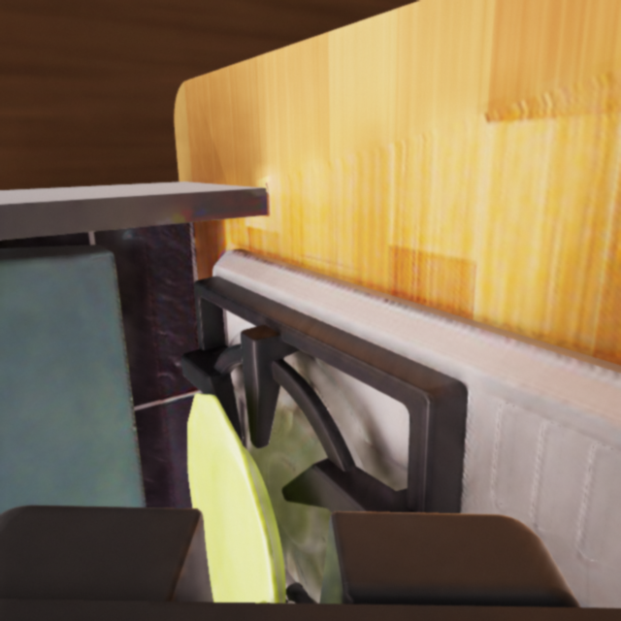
<question>Please report the distance between the lens and the surface at (607, 576). Roughly is fine.</question>
<answer>~9 cm</answer>
<question>Please report the distance between the lens and the surface at (486, 347). Roughly is fine.</question>
<answer>~11 cm</answer>
<question>Please report the distance between the lens and the surface at (345, 263). Roughly is fine.</question>
<answer>~16 cm</answer>
<question>Please report the distance between the lens and the surface at (159, 491). Roughly is fine.</question>
<answer>~29 cm</answer>
<question>Please report the distance between the lens and the surface at (533, 430). Roughly is fine.</question>
<answer>~10 cm</answer>
<question>Please report the distance between the lens and the surface at (430, 127). Roughly is fine.</question>
<answer>~13 cm</answer>
<question>i need the depth for the surface at (44, 287)
Roughly is fine.</question>
<answer>~20 cm</answer>
<question>What distance is there between the surface at (486, 347) and the surface at (345, 263)? Roughly is fine.</question>
<answer>~6 cm</answer>
